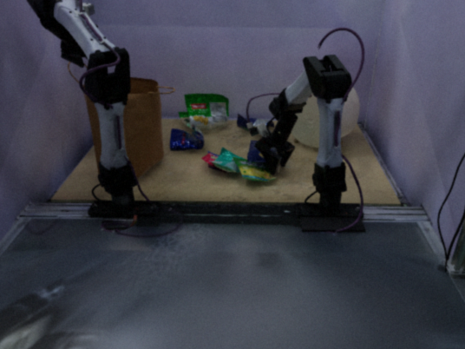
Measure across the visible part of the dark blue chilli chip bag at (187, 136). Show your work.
True size ≈ 13.2 cm
Edges: (170, 138), (203, 136)
Size in pixels = √((203 − 170)² + (138 − 136)²) = 33 px
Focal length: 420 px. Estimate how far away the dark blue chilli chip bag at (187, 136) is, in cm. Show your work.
Depth = focal length × true size ÷ size in pixels = 420 × 13.2 ÷ 33 = 168.0 cm
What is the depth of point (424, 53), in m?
1.31
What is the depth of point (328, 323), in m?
0.90
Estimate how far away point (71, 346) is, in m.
0.83
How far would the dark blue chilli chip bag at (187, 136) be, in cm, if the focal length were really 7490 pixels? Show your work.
Depth = focal length × true size ÷ size in pixels = 7490 × 13.2 ÷ 33 = 2996.0 cm
